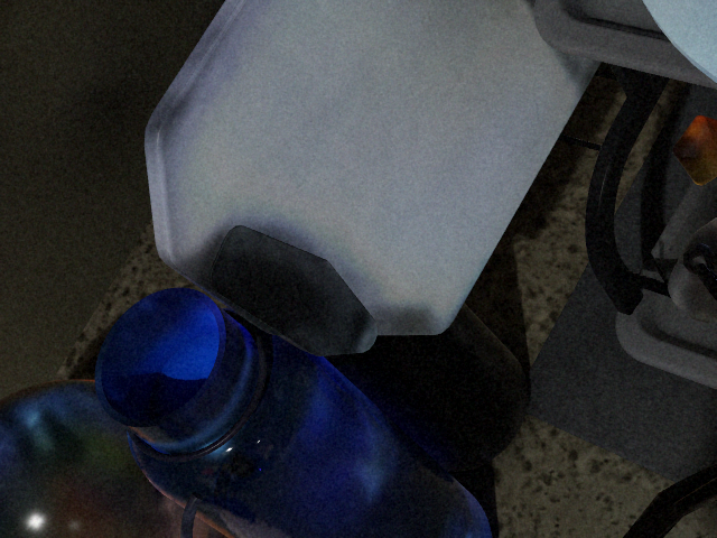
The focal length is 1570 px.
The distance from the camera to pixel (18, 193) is 0.97 m.
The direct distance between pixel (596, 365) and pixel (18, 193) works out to 0.37 m.
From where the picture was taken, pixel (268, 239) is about 0.63 m away.
